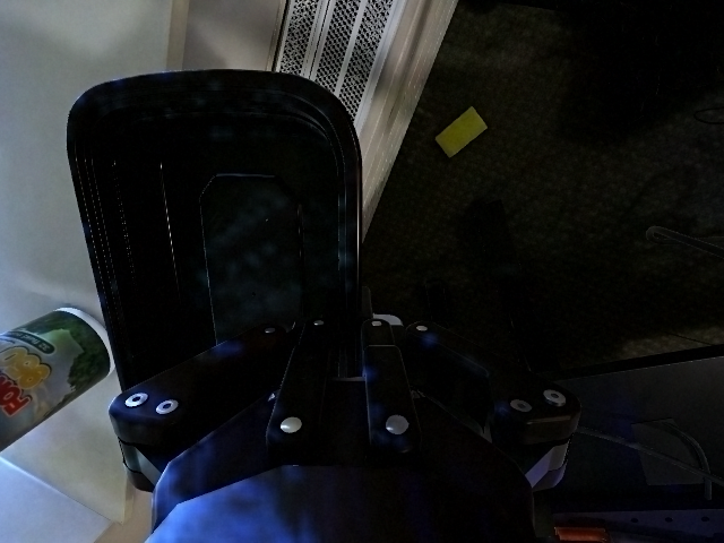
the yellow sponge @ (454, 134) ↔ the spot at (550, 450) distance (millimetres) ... 919
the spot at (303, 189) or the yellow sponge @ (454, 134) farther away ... yellow sponge @ (454, 134)
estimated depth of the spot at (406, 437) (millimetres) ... 77
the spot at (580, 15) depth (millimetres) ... 782
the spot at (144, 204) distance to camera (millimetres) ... 193
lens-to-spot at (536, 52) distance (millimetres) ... 822
